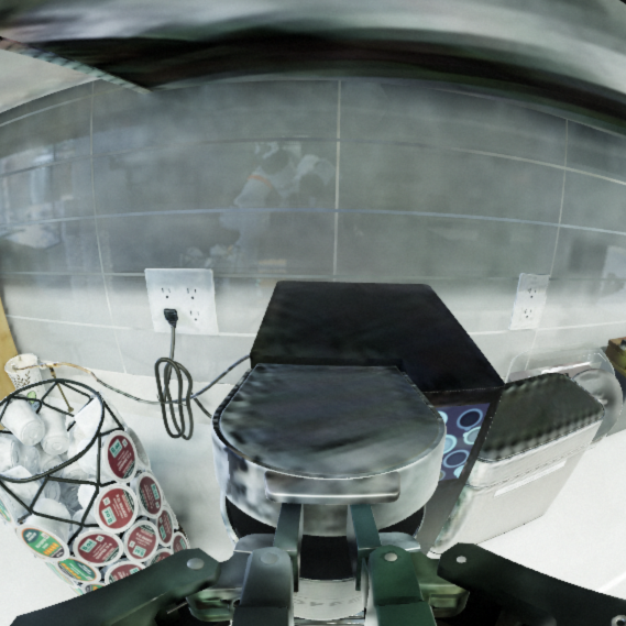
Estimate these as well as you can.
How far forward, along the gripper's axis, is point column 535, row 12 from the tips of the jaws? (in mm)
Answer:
14 millimetres
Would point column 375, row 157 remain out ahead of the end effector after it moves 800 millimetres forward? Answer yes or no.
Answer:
No
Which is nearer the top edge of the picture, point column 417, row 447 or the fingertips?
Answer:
Point column 417, row 447
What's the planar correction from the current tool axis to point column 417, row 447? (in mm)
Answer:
Right 40 millimetres, up 19 millimetres
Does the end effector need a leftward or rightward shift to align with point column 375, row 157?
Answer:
Right
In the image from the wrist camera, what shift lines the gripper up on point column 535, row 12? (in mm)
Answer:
Right 150 millimetres, up 279 millimetres
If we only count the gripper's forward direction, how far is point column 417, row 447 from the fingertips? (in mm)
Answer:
18 millimetres
